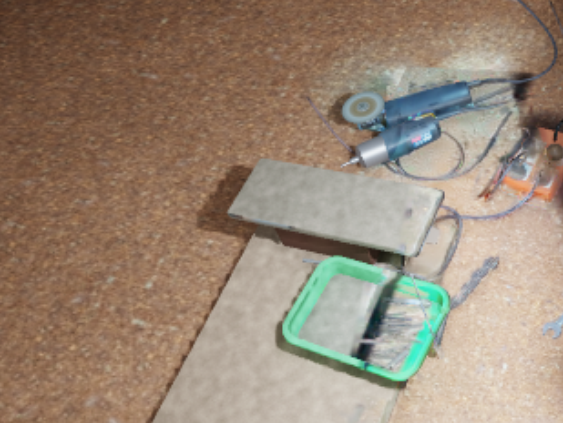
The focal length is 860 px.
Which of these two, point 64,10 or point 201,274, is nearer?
point 201,274

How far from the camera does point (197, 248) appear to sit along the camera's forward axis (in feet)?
5.905

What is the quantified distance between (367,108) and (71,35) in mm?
1030

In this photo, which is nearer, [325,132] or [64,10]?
[325,132]

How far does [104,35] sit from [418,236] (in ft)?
4.163

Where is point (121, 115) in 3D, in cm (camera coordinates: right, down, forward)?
(-38.6, -23.5, 215.9)

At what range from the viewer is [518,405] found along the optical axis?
53.79 inches

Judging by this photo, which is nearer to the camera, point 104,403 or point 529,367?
point 529,367

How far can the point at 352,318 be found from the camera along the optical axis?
1536 millimetres

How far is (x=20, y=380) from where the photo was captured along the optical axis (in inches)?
68.28

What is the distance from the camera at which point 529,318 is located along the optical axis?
4.767 feet

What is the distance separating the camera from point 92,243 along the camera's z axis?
6.253 ft

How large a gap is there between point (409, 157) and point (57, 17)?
4.093ft

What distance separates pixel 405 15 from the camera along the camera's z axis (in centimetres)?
207.2

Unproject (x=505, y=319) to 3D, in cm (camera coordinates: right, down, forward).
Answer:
(38.7, 18.9, 146.4)

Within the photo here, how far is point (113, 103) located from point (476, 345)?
1.166 meters

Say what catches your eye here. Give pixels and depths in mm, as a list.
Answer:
- blue angle grinder (392, 113): 1804 mm
- grey board (361, 199): 1587 mm
- green shallow plastic container (354, 294): 1566 mm

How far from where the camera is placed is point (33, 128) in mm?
2231
